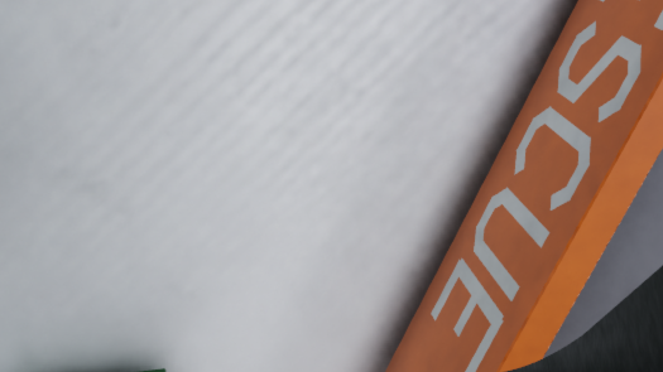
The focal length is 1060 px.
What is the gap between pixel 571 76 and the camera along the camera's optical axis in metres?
0.178

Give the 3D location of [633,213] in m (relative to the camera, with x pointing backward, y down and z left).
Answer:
(-0.193, 0.005, -0.053)

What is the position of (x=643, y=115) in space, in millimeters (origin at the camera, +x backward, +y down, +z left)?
(-156, -10, -44)

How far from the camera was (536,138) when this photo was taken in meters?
0.182

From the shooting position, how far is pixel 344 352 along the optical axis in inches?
8.06

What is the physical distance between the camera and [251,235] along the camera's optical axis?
19.2 cm

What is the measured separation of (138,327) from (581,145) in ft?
0.279

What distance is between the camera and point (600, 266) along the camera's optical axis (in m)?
0.196

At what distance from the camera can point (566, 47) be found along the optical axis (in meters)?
0.183

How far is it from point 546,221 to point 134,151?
0.228 feet

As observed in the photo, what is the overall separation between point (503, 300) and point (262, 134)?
1.95 inches

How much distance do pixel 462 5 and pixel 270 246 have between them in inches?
2.14

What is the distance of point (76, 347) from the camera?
19.3cm

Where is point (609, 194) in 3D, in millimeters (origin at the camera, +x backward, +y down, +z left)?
(-160, 1, -41)

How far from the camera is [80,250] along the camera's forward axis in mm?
186

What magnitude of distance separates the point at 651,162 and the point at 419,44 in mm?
45

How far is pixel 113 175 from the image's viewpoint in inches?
7.19
